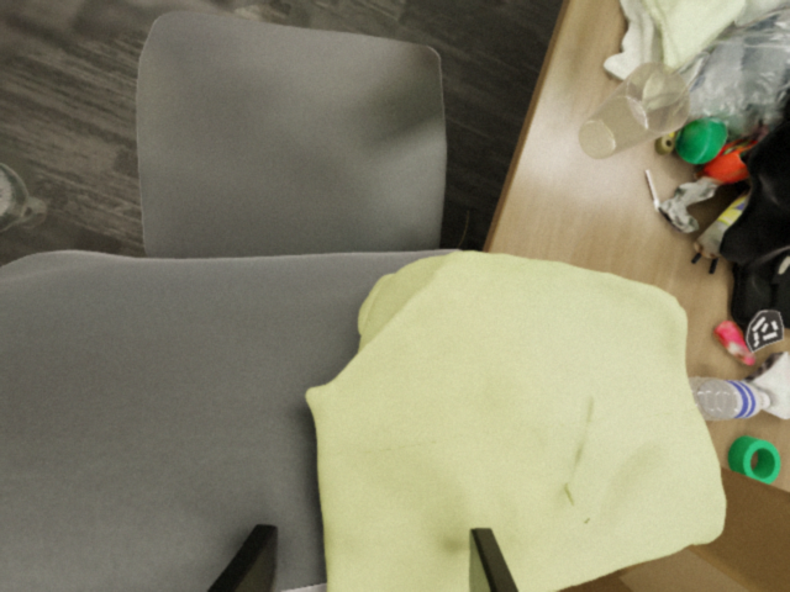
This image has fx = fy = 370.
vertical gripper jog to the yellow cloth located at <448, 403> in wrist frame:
Up: 5cm
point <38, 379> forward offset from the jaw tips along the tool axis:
4cm
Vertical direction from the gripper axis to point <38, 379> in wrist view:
Up
